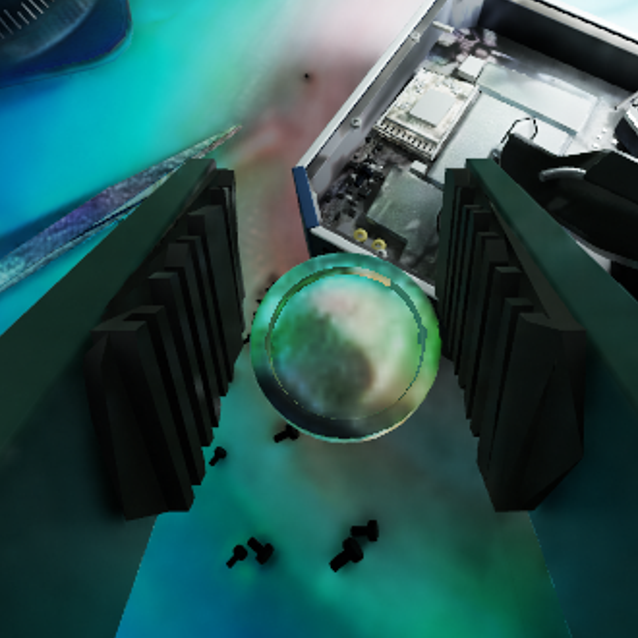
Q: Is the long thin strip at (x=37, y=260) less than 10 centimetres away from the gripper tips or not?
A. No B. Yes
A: A.
